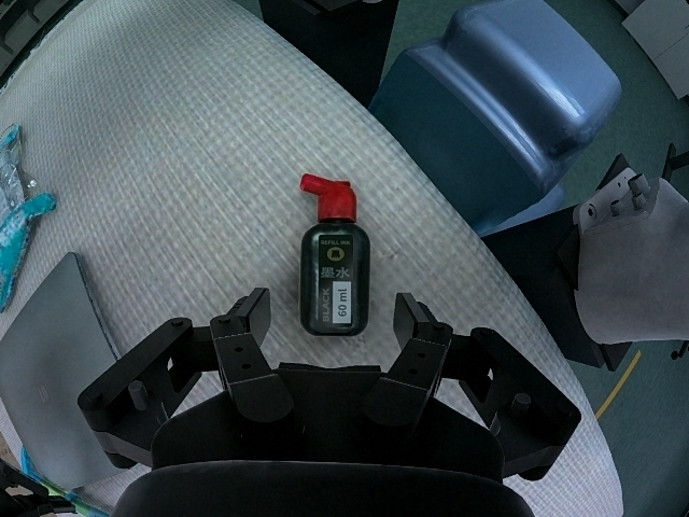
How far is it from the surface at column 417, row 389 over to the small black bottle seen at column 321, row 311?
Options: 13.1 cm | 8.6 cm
13.1 cm

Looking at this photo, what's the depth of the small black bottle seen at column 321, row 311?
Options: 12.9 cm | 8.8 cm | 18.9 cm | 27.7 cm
18.9 cm

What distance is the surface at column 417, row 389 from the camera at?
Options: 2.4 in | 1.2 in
2.4 in

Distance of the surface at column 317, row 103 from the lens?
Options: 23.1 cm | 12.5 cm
23.1 cm

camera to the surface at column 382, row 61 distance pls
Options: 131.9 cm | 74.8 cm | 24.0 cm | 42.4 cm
42.4 cm

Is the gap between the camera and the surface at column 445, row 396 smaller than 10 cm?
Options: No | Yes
No

